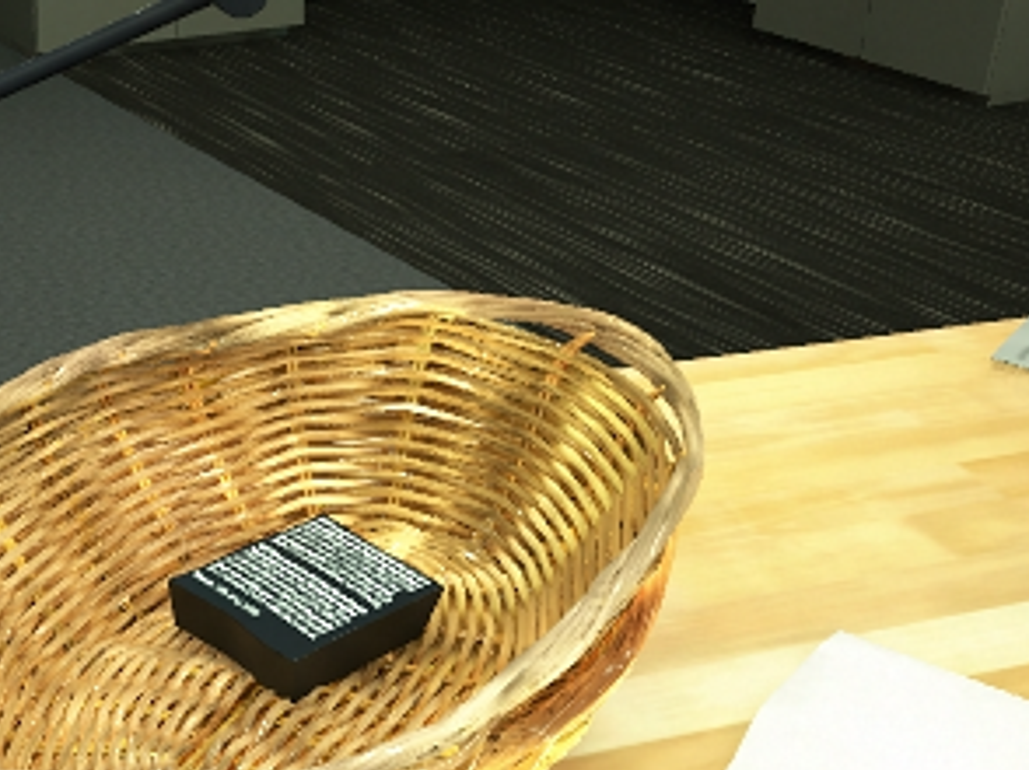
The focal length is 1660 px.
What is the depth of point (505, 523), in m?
0.423
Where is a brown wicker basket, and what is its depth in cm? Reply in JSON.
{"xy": [425, 453], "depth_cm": 44.1}
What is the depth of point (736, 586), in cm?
48.3
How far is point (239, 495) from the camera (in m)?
0.434
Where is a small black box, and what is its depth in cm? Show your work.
Pixel: (302, 589)
Edge pixels: (217, 647), (407, 563)
Size in the image = √((407 - 217)² + (647 - 563)²) = 208 px
Real size ≈ 4.9 cm
Distance from the camera = focal length × real size / size in the image = 1660 × 4.9 / 208 = 39.1 cm
